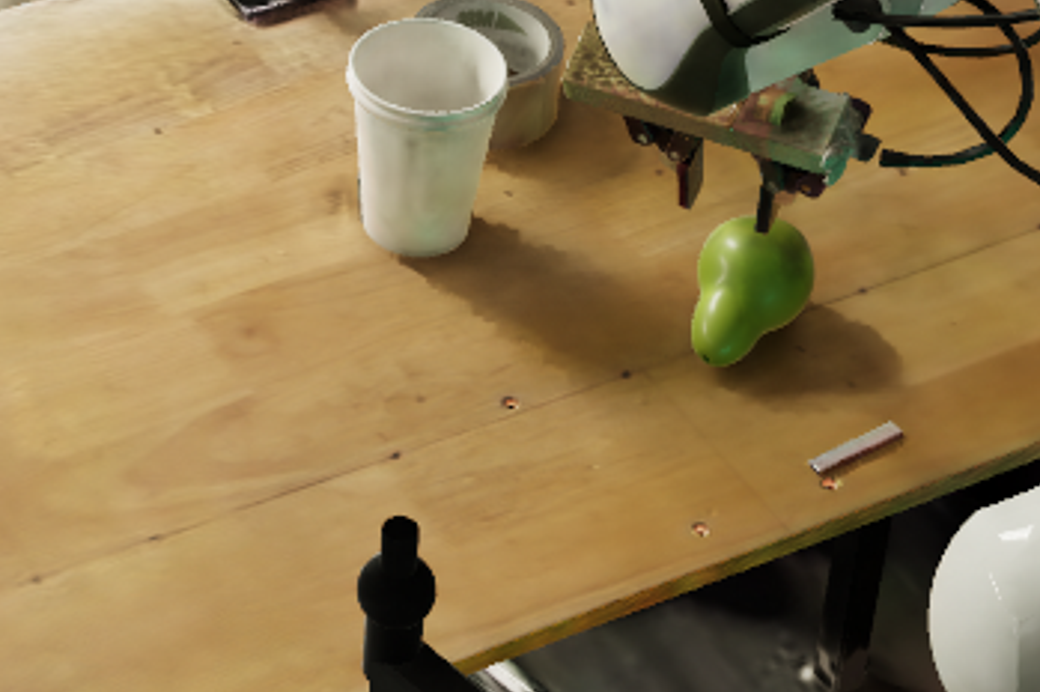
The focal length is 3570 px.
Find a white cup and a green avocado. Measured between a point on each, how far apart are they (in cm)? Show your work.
White cup: pixel (442, 135), depth: about 199.5 cm
Green avocado: pixel (752, 275), depth: about 197.2 cm
Offset in the image plane: about 18.5 cm
Depth offset = 199.5 - 197.2 = 2.3 cm
Distance = sqrt(offset in the image plane^2 + depth offset^2) = sqrt(18.5^2 + 2.3^2) = 18.6 cm
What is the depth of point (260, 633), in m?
1.824
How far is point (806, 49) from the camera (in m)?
1.635
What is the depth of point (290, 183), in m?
2.118
